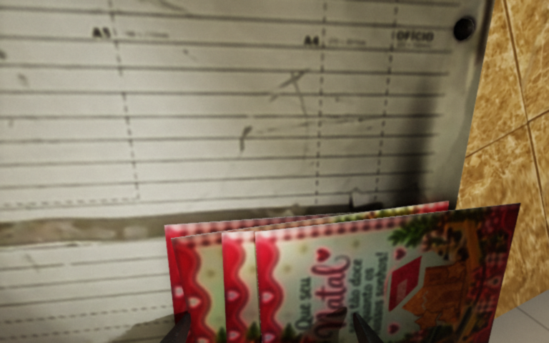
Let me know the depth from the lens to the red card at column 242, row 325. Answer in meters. 0.135
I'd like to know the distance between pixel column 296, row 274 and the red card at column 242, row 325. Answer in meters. 0.043
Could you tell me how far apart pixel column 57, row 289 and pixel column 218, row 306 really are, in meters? 0.079
